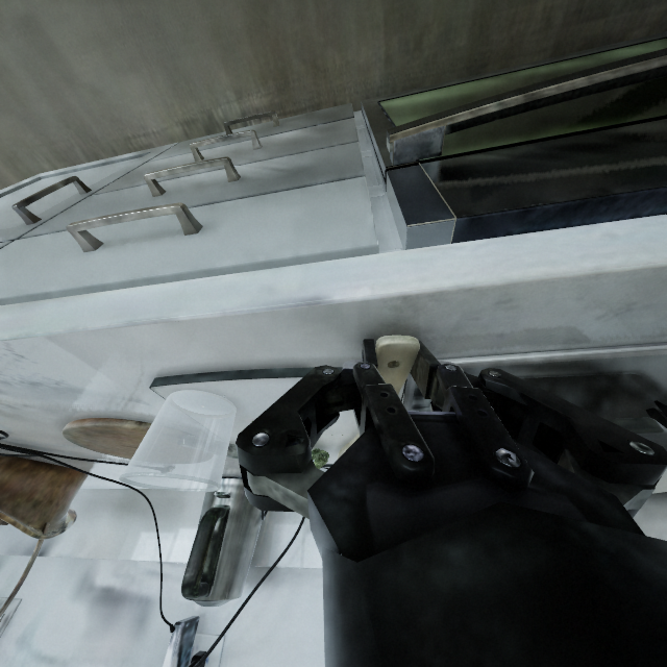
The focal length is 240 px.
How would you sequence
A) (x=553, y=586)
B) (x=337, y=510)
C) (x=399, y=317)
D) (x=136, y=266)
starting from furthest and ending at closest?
(x=136, y=266)
(x=399, y=317)
(x=337, y=510)
(x=553, y=586)

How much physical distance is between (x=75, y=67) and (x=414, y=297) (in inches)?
49.19

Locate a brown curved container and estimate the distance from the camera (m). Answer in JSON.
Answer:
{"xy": [43, 495], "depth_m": 0.457}

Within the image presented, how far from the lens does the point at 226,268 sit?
21.6cm

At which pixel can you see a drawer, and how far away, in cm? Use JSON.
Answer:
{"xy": [306, 136], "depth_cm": 50.1}

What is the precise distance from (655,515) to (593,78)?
1.581 feet

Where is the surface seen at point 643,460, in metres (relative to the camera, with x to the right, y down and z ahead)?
(0.092, 0.037, 0.072)

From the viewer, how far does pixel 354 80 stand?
727 mm

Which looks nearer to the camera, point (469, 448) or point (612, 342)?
point (469, 448)

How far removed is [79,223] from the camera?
0.27 m

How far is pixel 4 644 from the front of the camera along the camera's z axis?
0.56 metres

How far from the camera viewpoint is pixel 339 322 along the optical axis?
153 millimetres

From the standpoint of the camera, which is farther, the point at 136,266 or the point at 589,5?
the point at 589,5

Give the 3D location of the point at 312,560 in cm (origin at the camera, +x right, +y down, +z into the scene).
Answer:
(-4.7, 50.3, 54.3)

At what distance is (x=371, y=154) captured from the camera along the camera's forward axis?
1.353 feet

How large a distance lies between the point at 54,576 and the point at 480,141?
50.08 inches

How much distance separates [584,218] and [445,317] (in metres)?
0.15

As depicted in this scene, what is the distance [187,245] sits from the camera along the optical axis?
25.4 cm

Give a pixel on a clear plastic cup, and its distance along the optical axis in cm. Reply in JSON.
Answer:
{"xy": [197, 437], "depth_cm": 18.3}

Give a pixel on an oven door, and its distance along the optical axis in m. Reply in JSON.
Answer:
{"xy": [558, 82], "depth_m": 0.235}

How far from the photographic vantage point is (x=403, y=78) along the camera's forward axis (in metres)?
0.72
